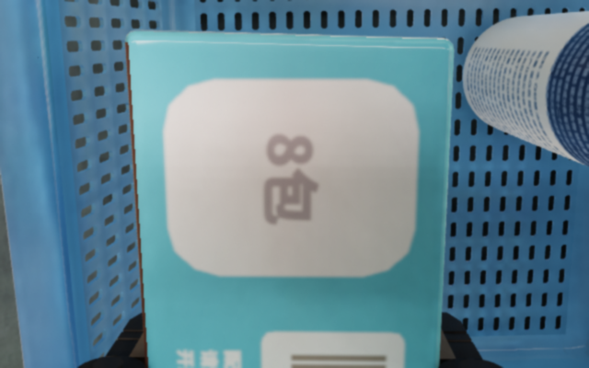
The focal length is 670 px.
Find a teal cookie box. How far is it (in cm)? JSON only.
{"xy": [266, 234], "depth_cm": 10.9}
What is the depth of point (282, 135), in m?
0.10
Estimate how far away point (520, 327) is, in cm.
32.3
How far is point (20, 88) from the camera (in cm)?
19.3
